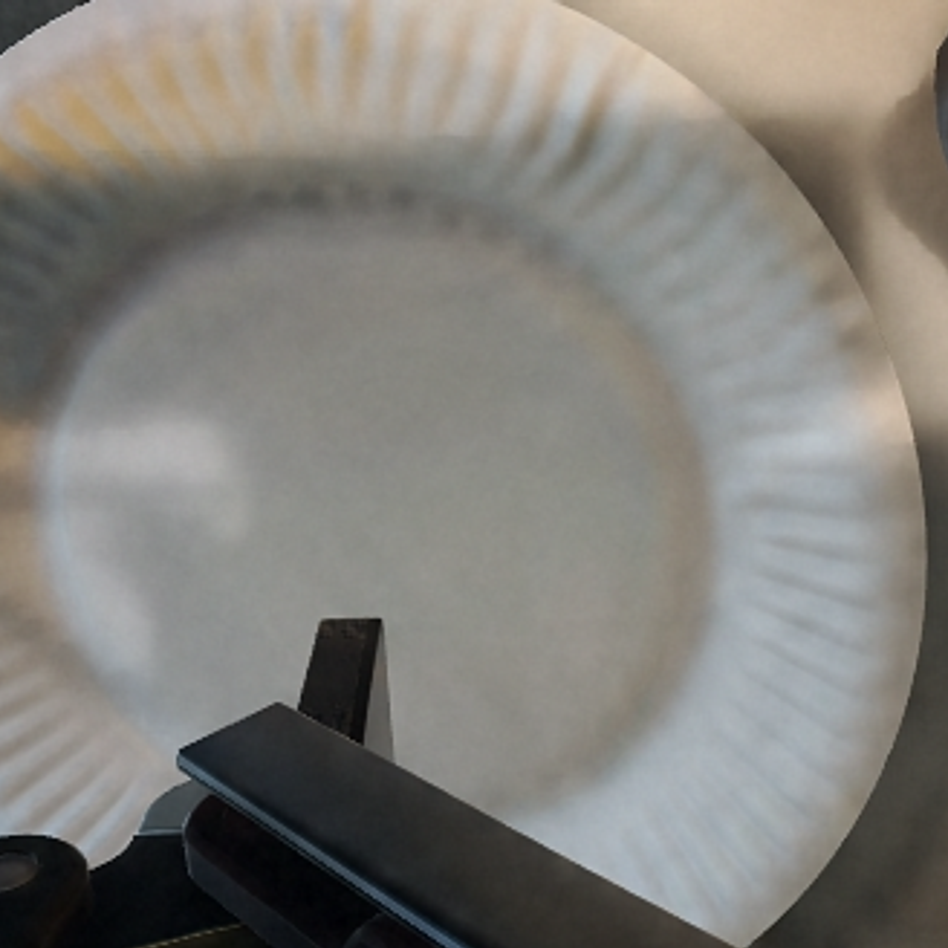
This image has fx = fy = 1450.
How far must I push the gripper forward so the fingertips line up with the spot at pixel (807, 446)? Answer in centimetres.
Along the tool axis, the spot at pixel (807, 446) sits beyond the tool tip by 10.5 centimetres.
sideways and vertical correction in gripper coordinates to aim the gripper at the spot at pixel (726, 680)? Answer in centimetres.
The sideways and vertical offset from the gripper's axis to the spot at pixel (726, 680) is 1.9 centimetres right and 6.3 centimetres down.
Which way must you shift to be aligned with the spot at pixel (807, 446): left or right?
The side of the gripper that the spot at pixel (807, 446) is on is the right.
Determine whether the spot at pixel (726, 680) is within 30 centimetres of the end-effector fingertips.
yes
